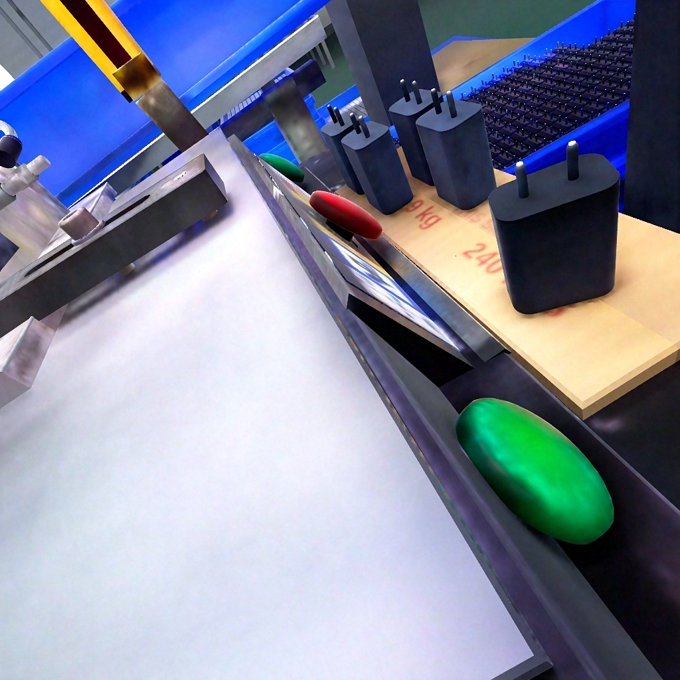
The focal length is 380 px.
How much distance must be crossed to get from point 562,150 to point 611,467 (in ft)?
1.901

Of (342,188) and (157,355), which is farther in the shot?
(342,188)

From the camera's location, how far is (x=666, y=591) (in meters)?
0.081

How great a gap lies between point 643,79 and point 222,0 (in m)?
0.391

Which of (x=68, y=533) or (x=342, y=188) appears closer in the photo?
(x=68, y=533)

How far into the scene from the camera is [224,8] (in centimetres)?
36.2

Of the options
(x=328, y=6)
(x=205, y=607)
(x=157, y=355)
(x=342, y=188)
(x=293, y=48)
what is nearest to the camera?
(x=205, y=607)

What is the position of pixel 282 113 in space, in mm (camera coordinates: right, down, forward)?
(-64, -251, 418)

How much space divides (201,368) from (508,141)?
2.299 feet

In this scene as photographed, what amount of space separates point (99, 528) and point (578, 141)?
2.205ft

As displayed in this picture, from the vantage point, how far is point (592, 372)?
0.425 feet

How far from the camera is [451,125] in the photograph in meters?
0.187

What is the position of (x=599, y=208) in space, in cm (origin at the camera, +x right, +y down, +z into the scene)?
(8.1, -4.1, 11.8)

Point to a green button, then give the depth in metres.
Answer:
(570, 512), 0.073 metres

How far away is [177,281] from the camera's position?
0.138 m

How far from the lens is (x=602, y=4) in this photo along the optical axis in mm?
771

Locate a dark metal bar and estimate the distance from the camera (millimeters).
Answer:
[92,246], 149 millimeters

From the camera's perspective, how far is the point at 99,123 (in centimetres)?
37.1

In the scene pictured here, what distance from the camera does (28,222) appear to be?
253 mm
